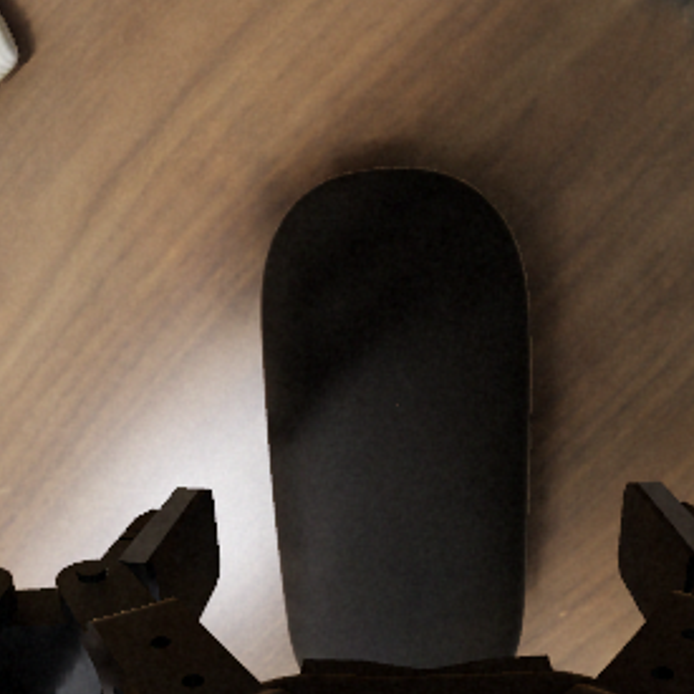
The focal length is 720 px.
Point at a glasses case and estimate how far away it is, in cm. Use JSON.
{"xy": [367, 485], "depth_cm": 17.3}
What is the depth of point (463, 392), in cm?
17.1
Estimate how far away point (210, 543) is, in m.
0.138
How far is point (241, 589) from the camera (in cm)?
21.7
